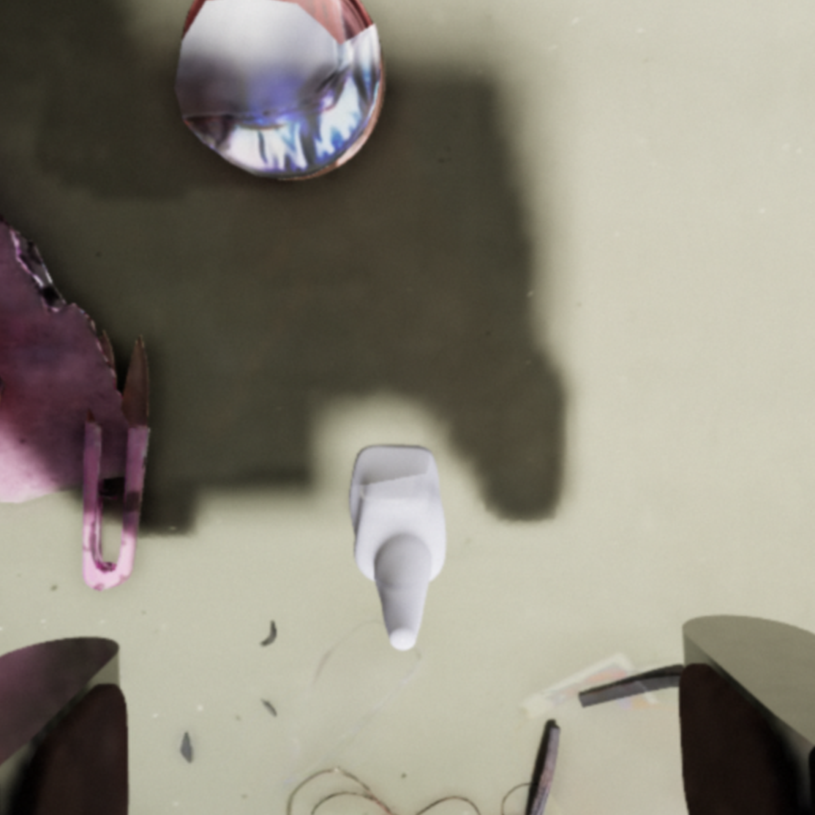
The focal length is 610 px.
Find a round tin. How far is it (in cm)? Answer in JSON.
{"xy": [266, 19], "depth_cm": 18.0}
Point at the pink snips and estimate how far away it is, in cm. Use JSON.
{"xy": [93, 564], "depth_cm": 23.4}
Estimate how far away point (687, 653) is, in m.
0.10
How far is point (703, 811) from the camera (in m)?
0.09
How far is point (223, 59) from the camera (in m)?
0.18
